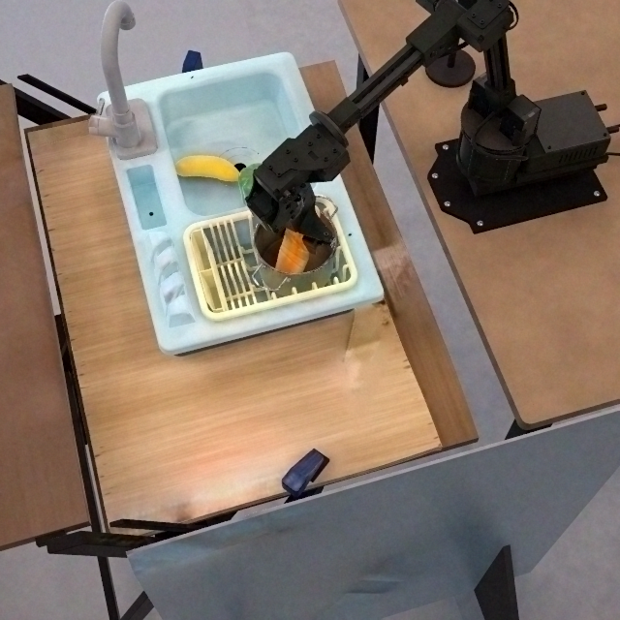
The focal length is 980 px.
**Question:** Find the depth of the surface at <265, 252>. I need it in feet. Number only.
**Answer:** 4.0

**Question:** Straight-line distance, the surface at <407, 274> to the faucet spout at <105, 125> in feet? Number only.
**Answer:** 1.4

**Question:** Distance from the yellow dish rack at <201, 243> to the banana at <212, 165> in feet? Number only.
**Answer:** 0.4

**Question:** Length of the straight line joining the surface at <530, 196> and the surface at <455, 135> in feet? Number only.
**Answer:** 0.5

